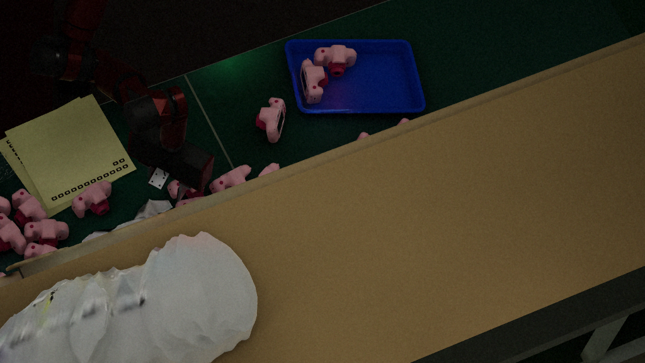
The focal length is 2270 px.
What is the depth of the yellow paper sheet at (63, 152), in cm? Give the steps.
Real size ≈ 19.1 cm
Edge pixels: (27, 170), (113, 130)
Size in the image = √((113 − 27)² + (170 − 130)²) = 95 px
Depth = focal length × real size / size in the image = 2270 × 19.1 / 95 = 456.4 cm
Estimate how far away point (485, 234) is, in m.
3.954
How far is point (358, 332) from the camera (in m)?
3.841
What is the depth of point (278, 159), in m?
4.500
